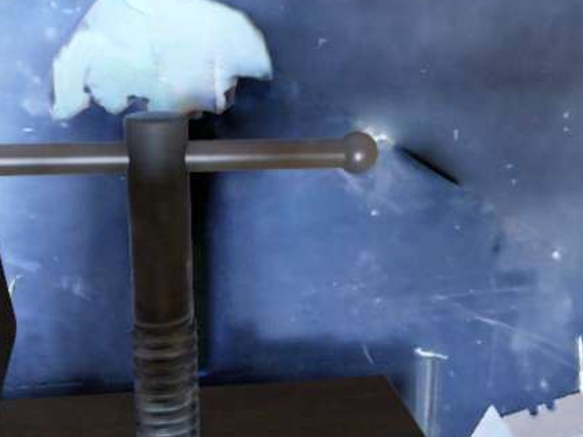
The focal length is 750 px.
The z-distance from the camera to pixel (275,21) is 21.8 cm.
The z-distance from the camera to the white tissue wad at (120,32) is 20.0 cm.
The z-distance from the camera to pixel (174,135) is 13.8 cm.
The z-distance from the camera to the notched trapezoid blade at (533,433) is 26.6 cm.
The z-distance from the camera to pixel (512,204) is 24.5 cm.
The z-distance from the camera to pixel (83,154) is 13.9 cm.
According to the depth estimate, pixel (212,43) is 20.5 cm from the camera.
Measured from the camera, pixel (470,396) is 25.9 cm away.
